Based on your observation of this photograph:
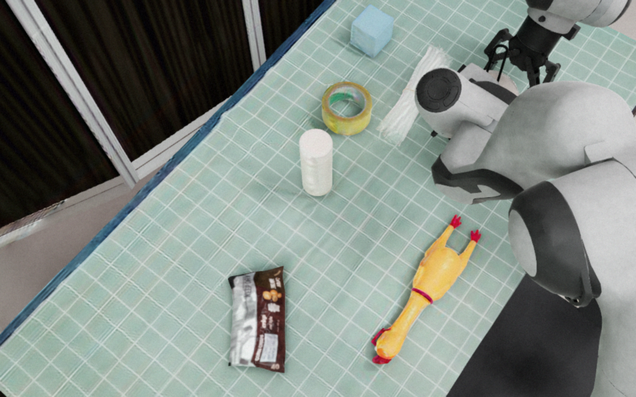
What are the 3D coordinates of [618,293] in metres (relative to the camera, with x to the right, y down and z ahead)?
(0.269, 0.085, 0.553)

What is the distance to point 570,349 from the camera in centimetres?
166.2

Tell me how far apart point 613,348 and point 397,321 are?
0.550 m

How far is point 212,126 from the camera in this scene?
1.322m

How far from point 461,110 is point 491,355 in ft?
3.152

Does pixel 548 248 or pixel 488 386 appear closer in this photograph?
pixel 548 248

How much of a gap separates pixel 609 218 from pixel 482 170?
253mm

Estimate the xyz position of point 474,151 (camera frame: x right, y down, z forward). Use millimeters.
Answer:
(234, -70, 923)

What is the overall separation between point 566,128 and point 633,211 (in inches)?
4.24

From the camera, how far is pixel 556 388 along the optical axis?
5.316ft

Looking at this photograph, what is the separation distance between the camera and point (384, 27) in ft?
4.401

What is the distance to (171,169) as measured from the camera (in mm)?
1281

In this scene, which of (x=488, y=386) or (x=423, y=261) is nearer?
(x=423, y=261)

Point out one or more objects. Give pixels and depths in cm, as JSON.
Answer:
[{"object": "snack bag", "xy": [259, 291], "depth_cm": 113.2}, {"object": "yellow tape roll", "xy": [356, 127], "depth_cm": 128.6}, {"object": "rubber chicken", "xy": [445, 266], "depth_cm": 112.4}, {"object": "blue block", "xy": [372, 32], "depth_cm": 133.6}, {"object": "white bottle", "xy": [320, 176], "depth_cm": 117.0}]

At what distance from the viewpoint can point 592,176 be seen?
0.567 m

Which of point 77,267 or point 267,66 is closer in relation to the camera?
point 77,267

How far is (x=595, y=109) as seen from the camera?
0.596 metres

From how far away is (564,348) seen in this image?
5.454ft
